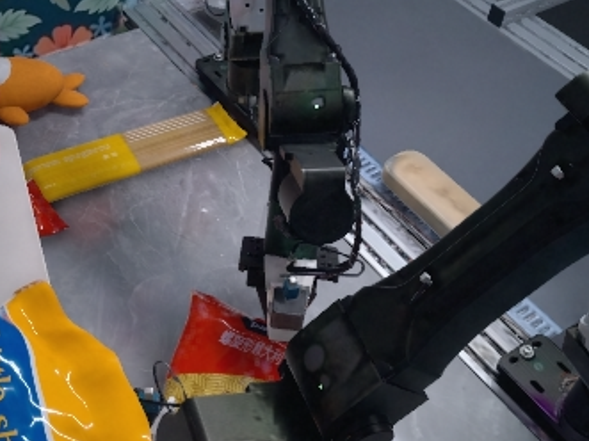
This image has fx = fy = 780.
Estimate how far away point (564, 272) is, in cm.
94.7
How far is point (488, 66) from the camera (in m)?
1.220
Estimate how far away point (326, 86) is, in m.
0.711
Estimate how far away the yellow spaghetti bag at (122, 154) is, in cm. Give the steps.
Real size ≈ 27.8 cm
Edges: (35, 182), (232, 119)
Apparent size = √((232 - 35)² + (182 - 119)²) = 207 px
Distance from the camera = focal length × real size / apparent size = 780 × 27.8 / 207 = 104.8 cm
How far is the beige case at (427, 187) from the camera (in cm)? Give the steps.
Real size ≈ 6.5 cm
Edges: (409, 207), (443, 172)
Apparent size = √((443 - 409)² + (207 - 172)²) = 49 px
Distance from the camera = focal length × real size / apparent size = 780 × 6.5 / 49 = 103.5 cm
